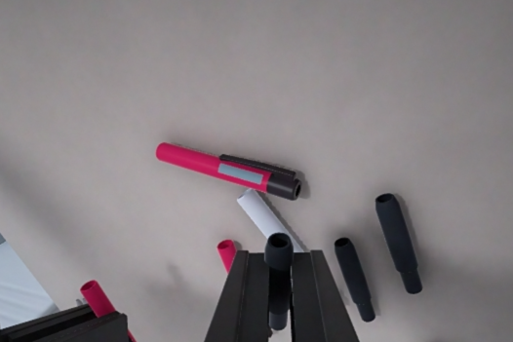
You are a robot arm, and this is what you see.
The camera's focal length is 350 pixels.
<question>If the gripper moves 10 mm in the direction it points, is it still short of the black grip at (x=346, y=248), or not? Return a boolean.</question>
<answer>true</answer>
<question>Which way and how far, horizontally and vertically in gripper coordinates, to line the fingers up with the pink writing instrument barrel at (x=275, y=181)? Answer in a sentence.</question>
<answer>The alignment correction needed for the pink writing instrument barrel at (x=275, y=181) in the gripper's own frame is 0.001 m left and 0.023 m up.</answer>
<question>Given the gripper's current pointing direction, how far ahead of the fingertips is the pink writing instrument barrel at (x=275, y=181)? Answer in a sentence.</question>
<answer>Along the gripper's pointing direction, the pink writing instrument barrel at (x=275, y=181) lies ahead of the fingertips by 0.044 m.</answer>
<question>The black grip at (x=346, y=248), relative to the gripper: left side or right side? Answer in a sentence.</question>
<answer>Aligning the TCP with the black grip at (x=346, y=248) requires a shift to the right.</answer>
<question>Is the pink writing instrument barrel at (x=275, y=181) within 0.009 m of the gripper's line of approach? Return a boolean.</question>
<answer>false</answer>
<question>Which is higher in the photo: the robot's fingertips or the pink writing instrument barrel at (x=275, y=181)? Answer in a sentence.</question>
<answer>In the photo, the pink writing instrument barrel at (x=275, y=181) appears higher than the robot's fingertips.</answer>
